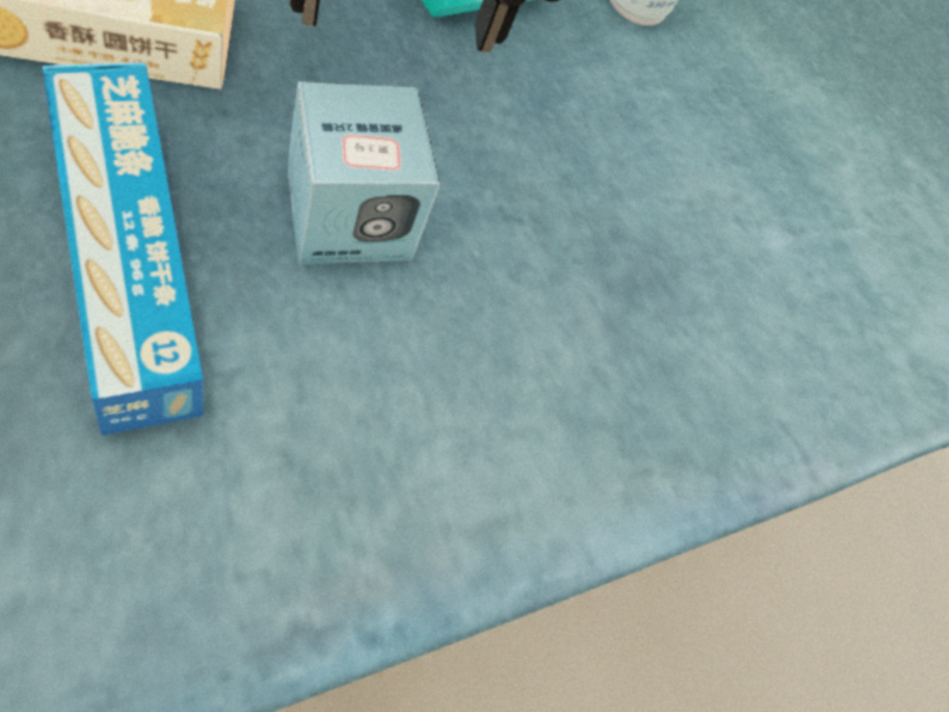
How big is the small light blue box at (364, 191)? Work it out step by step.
True size: about 10.7 cm
Edges: (364, 86), (364, 262)
Apparent size = 262 - 86 = 176 px
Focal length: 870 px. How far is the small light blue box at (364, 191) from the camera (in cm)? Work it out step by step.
Distance = focal length * true size / apparent size = 870 * 10.7 / 176 = 52.9 cm
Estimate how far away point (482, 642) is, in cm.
118.6
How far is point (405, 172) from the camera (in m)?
0.485
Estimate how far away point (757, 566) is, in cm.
137.5
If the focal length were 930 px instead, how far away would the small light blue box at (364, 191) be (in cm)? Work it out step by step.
Distance = focal length * true size / apparent size = 930 * 10.7 / 176 = 56.5 cm
